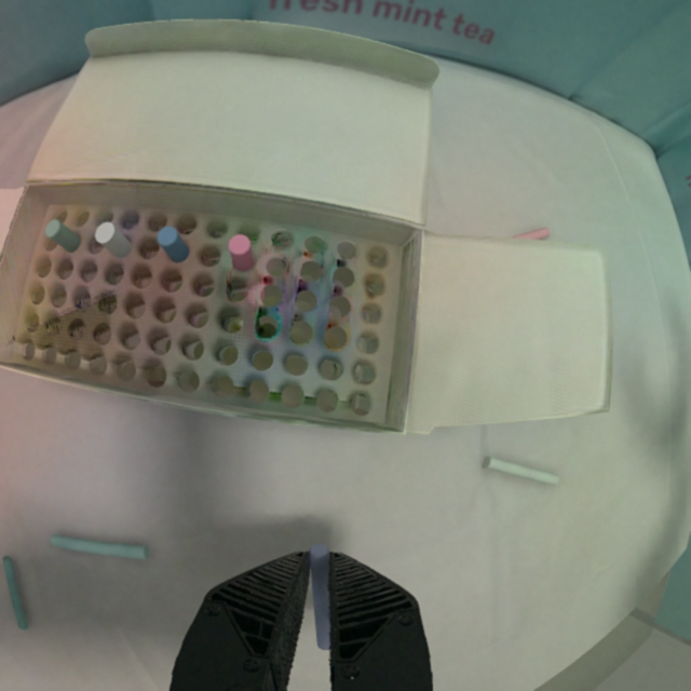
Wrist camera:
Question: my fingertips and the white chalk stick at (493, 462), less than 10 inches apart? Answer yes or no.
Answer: Yes.

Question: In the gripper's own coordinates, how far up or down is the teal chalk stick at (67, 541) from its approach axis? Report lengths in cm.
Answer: down by 2.9

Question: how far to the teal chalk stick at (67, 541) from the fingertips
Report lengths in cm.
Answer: 16.2

